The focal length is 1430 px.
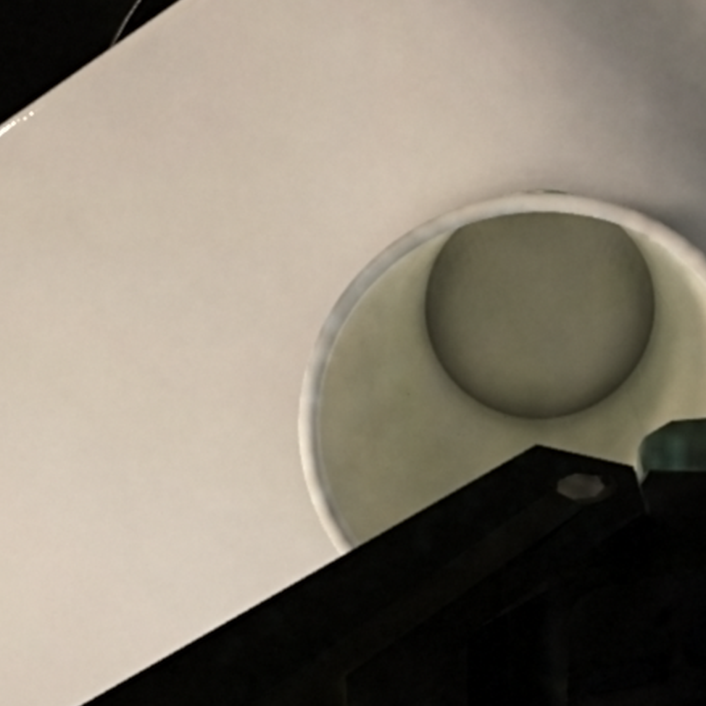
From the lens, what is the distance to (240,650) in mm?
100

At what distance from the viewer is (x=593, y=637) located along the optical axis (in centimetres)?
11.7

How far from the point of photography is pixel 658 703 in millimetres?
122

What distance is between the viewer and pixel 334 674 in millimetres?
97

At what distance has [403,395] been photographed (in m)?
0.333

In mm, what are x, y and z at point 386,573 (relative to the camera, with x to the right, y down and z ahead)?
(3, 17, 108)

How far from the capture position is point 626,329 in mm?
358

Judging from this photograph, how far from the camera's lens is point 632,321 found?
1.172 ft

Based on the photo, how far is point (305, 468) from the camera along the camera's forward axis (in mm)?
269

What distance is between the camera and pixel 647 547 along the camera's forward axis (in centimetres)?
11.8
